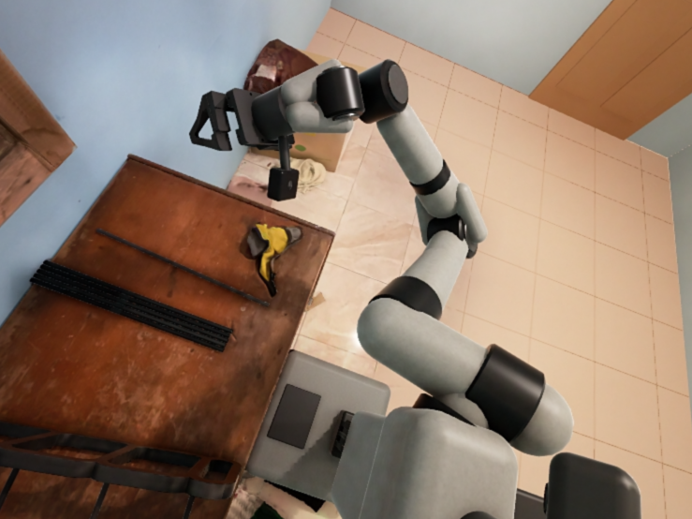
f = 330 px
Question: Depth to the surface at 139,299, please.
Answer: 78.2 cm

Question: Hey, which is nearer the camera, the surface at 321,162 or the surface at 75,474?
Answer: The surface at 75,474

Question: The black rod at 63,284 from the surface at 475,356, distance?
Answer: 88.5 cm

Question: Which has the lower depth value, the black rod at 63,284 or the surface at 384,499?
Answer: The surface at 384,499

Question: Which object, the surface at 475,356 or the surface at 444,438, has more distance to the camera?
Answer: The surface at 475,356

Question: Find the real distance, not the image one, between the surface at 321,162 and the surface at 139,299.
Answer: 135.7 cm

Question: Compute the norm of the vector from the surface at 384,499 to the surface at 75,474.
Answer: 49.6 cm

